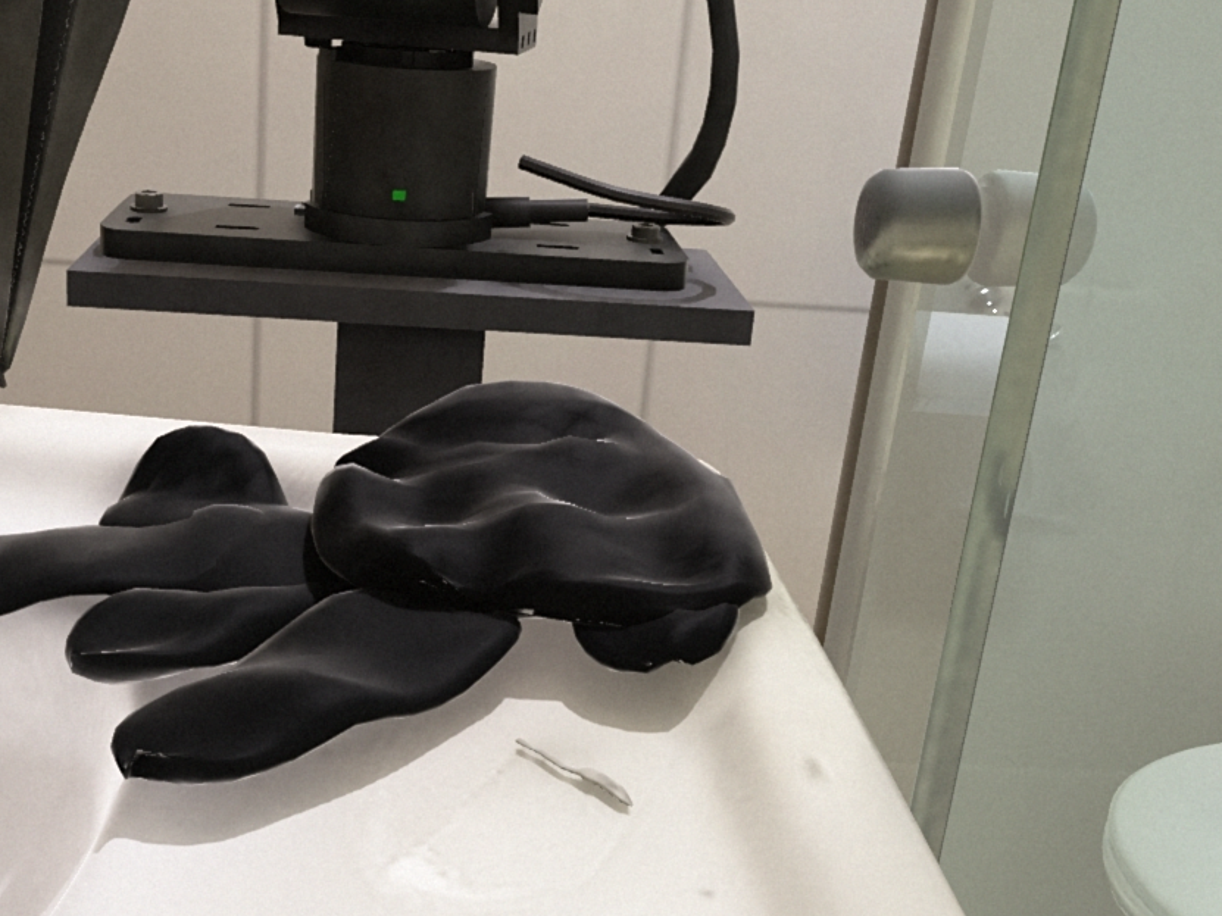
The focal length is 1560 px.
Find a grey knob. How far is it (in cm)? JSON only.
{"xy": [903, 225], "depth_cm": 32.7}
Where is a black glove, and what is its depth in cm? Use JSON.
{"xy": [518, 463], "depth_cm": 29.7}
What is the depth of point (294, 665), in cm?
23.7
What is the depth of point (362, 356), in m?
0.534
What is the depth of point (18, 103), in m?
0.199
